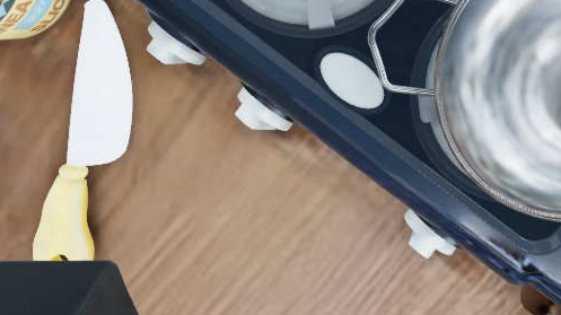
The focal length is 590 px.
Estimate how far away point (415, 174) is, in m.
0.239
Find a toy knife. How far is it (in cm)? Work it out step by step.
Position in the image: (96, 104)
Edge pixels: (66, 257), (116, 26)
Size in pixels = √((116 - 66)² + (257 - 26)²) = 236 px
Physical size ≈ 10.8 cm
Distance from the camera = focal length × physical size / size in pixels = 590 × 10.8 / 236 = 27.0 cm
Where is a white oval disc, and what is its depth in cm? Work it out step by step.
Position in the image: (349, 78)
Edge pixels: (321, 60), (382, 100)
Size in pixels = √((382 - 321)² + (100 - 60)²) = 73 px
Physical size ≈ 2.9 cm
Distance from the camera = focal length × physical size / size in pixels = 590 × 2.9 / 73 = 23.4 cm
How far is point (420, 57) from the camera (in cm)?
23.5
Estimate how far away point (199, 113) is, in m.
0.279
